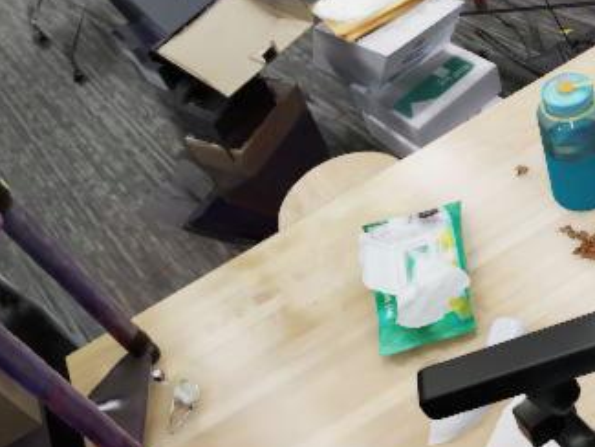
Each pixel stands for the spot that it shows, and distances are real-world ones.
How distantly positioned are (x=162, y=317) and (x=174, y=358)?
0.096 m

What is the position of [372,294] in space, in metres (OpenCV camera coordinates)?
(0.117, 0.110, 1.252)

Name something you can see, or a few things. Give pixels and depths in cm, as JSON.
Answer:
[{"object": "blue water bottle", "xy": [566, 147], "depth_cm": 110.8}]

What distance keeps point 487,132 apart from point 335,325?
17.26 inches

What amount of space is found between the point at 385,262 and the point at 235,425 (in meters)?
0.326

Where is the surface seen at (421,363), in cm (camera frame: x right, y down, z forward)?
(17.7, 19.9, 113.9)

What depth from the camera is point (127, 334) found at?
1267 mm

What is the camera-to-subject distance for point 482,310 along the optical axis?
3.801ft

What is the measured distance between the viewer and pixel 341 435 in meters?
1.113

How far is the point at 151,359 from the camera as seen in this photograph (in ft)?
4.284

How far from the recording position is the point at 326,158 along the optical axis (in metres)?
2.874

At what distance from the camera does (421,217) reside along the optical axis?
1.277m

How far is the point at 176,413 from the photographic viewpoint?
1243 millimetres

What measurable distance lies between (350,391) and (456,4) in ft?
5.325

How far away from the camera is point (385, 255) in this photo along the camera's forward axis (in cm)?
120.8
